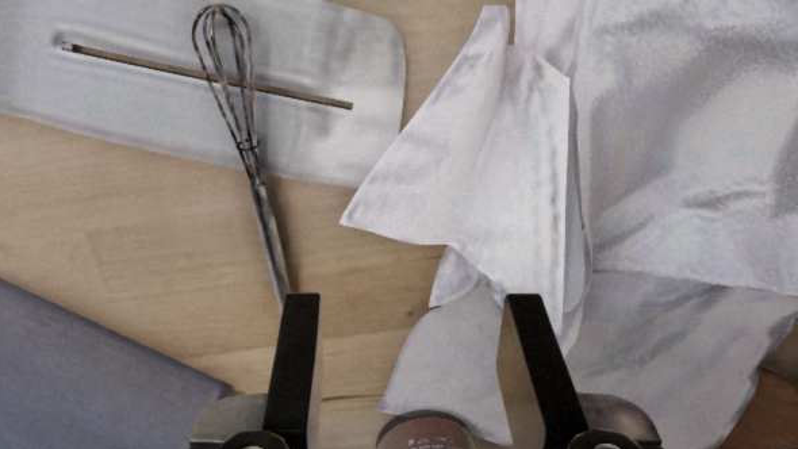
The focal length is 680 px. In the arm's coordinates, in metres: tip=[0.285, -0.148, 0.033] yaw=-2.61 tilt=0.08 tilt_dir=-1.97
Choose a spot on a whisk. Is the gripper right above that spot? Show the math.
Whisk: at (259, 194)
Going straight down, the gripper lands at: (371, 128)
Error right in the picture: about -0.041 m
Error up in the picture: about -0.020 m
Picture right, in the arm's axes = (cos(yaw), sin(yaw)) = (cos(-2.61), sin(-2.61)) = (-0.862, -0.507)
Picture up, in the arm's axes = (-sin(yaw), cos(yaw)) = (0.507, -0.862)
Move = error right * picture right + error up * picture up = -0.041 * (-0.862, -0.507) + (-0.020) * (0.507, -0.862) = (0.025, 0.038) m
Goal = tip + move = (0.285, -0.148) + (0.025, 0.038) = (0.310, -0.110) m
Length of the move = sqrt(0.025^2 + 0.038^2) = 0.045 m
Lined up (within 0.02 m)? 0.045 >= 0.02, so no
